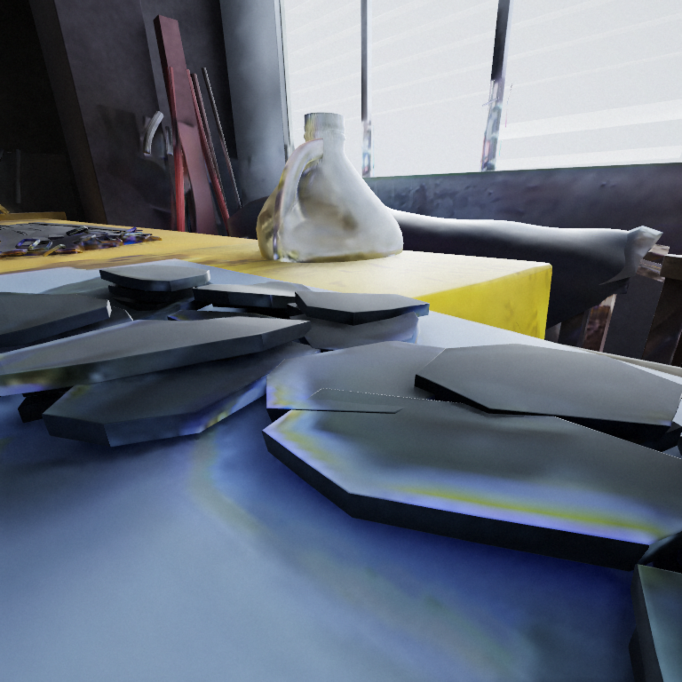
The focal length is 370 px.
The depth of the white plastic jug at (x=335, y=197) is thirty-five centimetres.
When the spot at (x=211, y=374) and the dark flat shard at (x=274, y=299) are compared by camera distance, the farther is the dark flat shard at (x=274, y=299).
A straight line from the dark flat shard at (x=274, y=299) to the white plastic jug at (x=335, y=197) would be twenty-three centimetres long.
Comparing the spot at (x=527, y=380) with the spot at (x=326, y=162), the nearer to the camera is the spot at (x=527, y=380).
